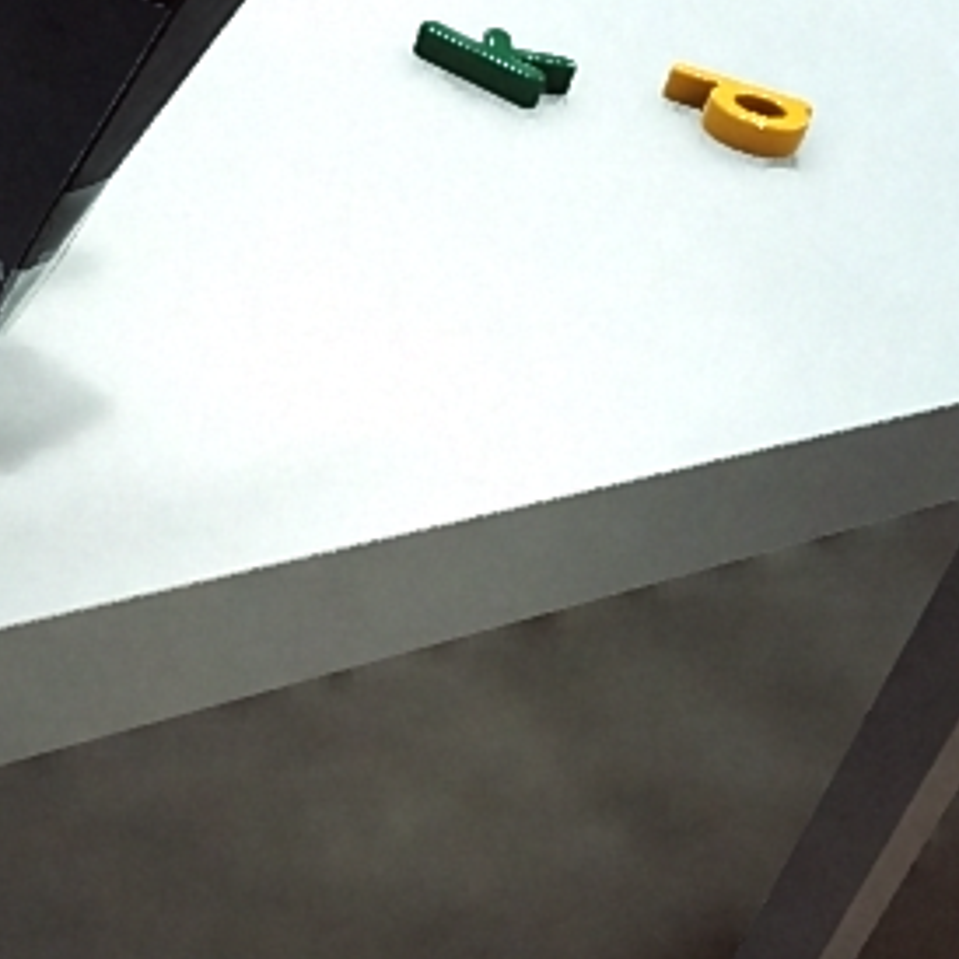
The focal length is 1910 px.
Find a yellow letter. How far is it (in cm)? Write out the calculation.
Position in the image: (764, 120)
Endpoints: (662, 92), (804, 136)
Size in the image = √((804 - 662)² + (136 - 92)²) = 149 px
True size ≈ 3.4 cm
Depth = focal length × true size / size in the image = 1910 × 3.4 / 149 = 43.6 cm
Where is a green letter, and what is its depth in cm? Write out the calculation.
Position in the image: (530, 78)
Endpoints: (420, 27), (566, 92)
Size in the image = √((566 - 420)² + (92 - 27)²) = 160 px
True size ≈ 3.4 cm
Depth = focal length × true size / size in the image = 1910 × 3.4 / 160 = 40.6 cm
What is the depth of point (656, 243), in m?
0.364
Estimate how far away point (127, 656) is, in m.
0.251
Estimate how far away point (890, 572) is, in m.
1.726
